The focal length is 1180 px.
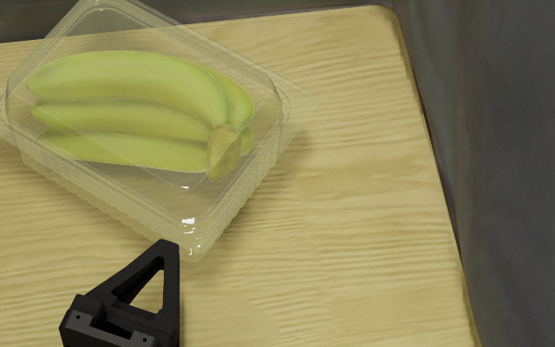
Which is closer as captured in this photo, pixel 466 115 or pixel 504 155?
pixel 504 155

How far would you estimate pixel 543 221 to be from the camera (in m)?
0.617

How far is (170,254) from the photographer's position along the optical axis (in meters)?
0.811

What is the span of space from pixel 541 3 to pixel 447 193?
0.389 metres

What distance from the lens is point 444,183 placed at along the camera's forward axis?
0.935 metres

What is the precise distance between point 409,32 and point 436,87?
0.060m

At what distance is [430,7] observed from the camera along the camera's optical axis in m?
0.857

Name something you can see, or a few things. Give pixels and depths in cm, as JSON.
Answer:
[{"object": "clear plastic clamshell container", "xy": [200, 148], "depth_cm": 82.3}]

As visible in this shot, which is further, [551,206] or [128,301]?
[128,301]

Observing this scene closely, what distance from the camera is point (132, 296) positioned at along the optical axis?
2.675 feet

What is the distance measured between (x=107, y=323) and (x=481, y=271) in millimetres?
245

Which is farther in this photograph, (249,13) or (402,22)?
(249,13)

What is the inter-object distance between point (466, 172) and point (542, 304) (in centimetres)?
13.1

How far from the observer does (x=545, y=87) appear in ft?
1.863

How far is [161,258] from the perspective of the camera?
81.3 cm

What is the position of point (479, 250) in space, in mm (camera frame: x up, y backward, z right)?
(-49, -754, 129)

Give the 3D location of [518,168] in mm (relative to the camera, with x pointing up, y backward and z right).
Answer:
(3, -631, 129)

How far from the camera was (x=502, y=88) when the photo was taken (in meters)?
0.627
